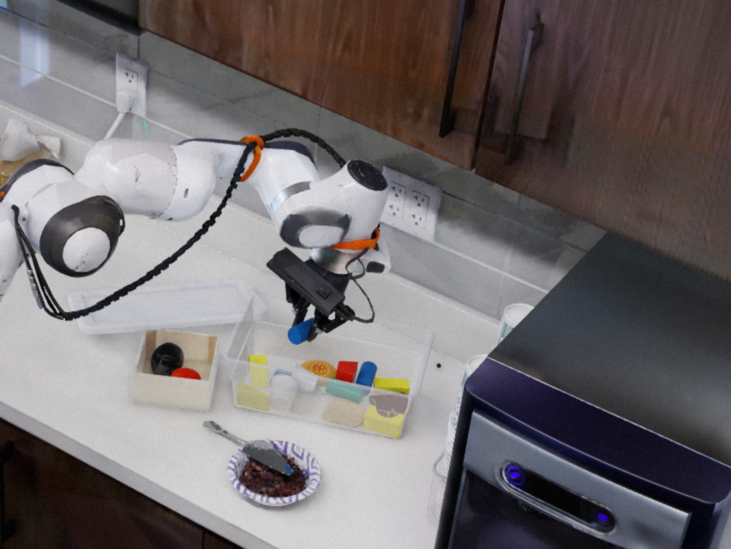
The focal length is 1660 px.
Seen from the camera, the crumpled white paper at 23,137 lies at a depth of three hundred twenty-one centimetres.
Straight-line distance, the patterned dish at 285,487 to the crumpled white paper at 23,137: ninety-nine centimetres.
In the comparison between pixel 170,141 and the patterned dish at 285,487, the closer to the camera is the patterned dish at 285,487.
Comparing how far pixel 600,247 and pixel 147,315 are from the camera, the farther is pixel 147,315.
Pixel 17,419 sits two hundred seventy-six centimetres from the camera.
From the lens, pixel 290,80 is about two hundred forty-eight centimetres away.
